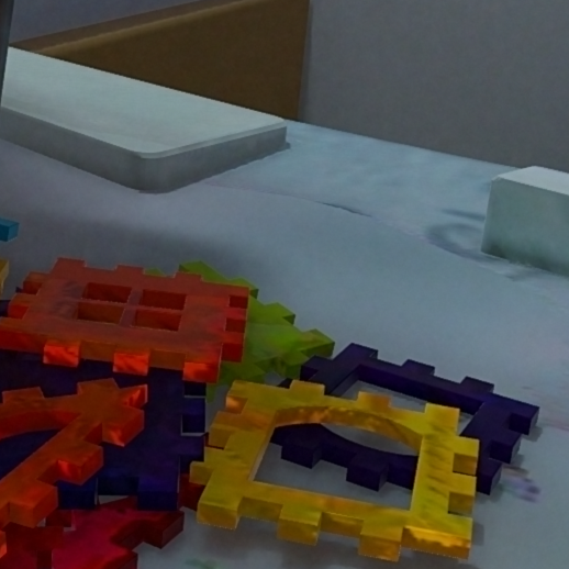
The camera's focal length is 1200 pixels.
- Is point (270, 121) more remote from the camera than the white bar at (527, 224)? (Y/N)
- Y
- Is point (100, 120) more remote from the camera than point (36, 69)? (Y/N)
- N
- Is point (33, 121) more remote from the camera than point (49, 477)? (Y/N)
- Y
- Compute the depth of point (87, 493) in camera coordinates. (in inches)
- 8.1 inches
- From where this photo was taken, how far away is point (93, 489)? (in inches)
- 8.1 inches
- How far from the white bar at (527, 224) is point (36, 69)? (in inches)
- 9.0 inches
